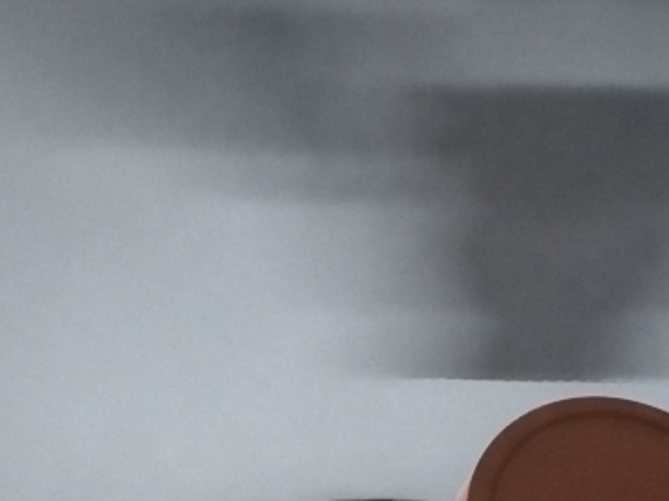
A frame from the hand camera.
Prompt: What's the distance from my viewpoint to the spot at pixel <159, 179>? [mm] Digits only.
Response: 170

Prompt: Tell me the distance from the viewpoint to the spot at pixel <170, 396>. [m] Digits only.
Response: 0.205

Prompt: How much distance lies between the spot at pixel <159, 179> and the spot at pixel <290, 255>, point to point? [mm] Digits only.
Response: 22

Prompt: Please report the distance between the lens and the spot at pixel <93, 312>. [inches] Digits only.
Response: 7.5

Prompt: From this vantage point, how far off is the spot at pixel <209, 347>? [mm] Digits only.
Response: 196

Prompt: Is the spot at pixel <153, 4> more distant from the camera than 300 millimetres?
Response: no

